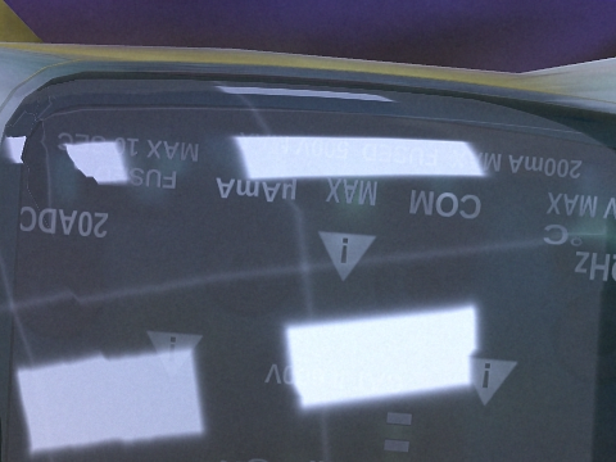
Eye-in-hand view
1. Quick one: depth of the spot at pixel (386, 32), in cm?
approximately 17.3 centimeters
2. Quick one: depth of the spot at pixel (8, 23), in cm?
approximately 19.7 centimeters
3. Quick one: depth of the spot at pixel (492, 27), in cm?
approximately 16.7 centimeters
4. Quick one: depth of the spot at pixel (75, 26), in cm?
approximately 18.1 centimeters
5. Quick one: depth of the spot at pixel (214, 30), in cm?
approximately 17.8 centimeters
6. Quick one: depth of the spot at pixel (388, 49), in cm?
approximately 18.3 centimeters
